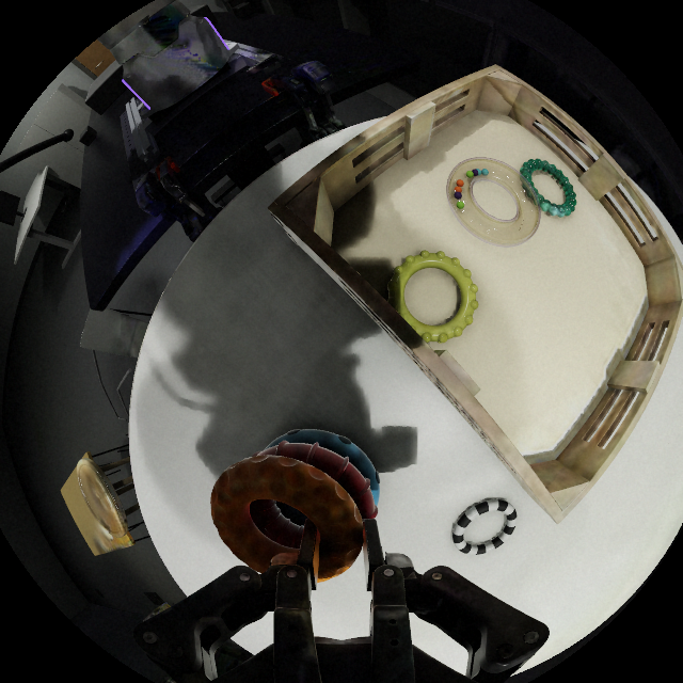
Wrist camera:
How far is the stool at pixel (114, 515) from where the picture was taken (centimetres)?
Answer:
64.8
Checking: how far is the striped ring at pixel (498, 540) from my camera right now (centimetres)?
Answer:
16.3
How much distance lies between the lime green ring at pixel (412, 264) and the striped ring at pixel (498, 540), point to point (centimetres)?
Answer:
24.9
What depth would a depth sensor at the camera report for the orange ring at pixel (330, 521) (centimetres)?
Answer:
10.5
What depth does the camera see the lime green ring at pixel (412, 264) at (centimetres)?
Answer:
17.9
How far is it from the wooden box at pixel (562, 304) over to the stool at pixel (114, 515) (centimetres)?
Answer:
142.5
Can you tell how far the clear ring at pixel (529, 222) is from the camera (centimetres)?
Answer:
15.6
